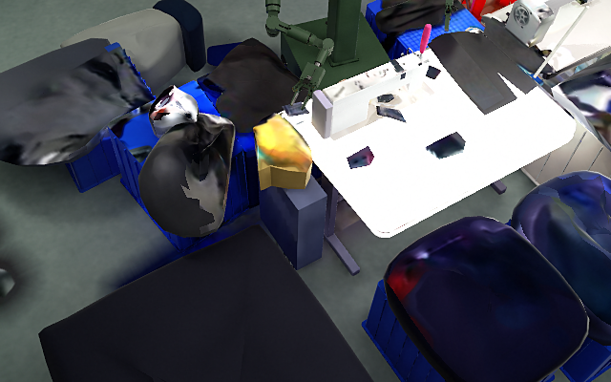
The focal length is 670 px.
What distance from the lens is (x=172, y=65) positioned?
4222 millimetres

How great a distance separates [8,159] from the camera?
3.451 m

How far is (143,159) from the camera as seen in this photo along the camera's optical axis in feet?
10.813

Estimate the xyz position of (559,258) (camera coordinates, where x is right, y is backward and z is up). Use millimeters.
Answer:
(1115, -2923, -295)

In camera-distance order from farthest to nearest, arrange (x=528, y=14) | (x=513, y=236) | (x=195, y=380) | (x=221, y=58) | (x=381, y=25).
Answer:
(x=221, y=58)
(x=381, y=25)
(x=528, y=14)
(x=513, y=236)
(x=195, y=380)

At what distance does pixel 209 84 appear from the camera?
3.575 meters

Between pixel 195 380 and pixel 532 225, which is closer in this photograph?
pixel 195 380

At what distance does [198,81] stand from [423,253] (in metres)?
1.589

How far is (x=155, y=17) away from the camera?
410.6cm

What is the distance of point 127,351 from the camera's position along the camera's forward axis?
2720 mm

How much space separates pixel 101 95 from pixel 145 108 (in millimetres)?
366

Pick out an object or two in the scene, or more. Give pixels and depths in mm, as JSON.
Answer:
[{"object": "yellow sack", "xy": [284, 156], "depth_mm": 3035}, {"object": "blue-grey box", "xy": [304, 214], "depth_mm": 3100}, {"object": "grey packet", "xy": [292, 109], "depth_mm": 3229}, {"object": "dark grey fabric panel", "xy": [462, 61], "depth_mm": 3442}, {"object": "white sewing machine", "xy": [330, 113], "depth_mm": 2991}]

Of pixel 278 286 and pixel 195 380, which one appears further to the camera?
pixel 278 286

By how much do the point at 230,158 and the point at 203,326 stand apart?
0.860 metres

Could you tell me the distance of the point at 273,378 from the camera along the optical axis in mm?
2680

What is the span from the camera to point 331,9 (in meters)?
3.720

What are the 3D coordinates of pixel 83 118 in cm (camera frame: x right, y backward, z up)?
(-118.5, -355.9, 38.5)

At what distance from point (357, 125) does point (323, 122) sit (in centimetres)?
22.1
